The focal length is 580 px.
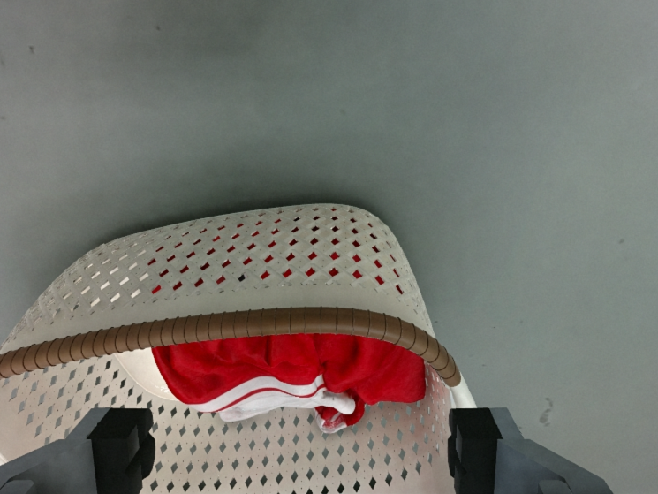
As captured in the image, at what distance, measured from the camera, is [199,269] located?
33.2 cm

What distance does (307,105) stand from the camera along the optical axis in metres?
0.37

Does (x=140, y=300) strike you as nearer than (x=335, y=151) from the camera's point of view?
Yes

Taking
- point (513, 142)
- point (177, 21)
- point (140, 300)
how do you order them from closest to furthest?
1. point (140, 300)
2. point (177, 21)
3. point (513, 142)

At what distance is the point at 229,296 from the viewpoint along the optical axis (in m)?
0.31

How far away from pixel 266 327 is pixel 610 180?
27.1 centimetres

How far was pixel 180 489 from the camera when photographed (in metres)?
0.46

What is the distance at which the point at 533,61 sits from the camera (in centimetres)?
34.9

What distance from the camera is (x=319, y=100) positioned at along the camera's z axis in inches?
14.42

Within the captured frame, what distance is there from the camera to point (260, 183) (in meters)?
0.40

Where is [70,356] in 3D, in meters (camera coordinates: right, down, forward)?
(-0.122, 0.052, 0.280)

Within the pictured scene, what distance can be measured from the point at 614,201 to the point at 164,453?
0.40 m

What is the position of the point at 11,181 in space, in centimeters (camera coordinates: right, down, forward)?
(-21.7, -4.5, 40.4)

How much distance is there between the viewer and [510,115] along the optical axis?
0.37 m

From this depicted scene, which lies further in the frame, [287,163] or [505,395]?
[505,395]

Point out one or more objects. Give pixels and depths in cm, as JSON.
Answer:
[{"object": "laundry basket", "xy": [109, 293], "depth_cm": 33.3}]

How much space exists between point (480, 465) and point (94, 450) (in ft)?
0.29
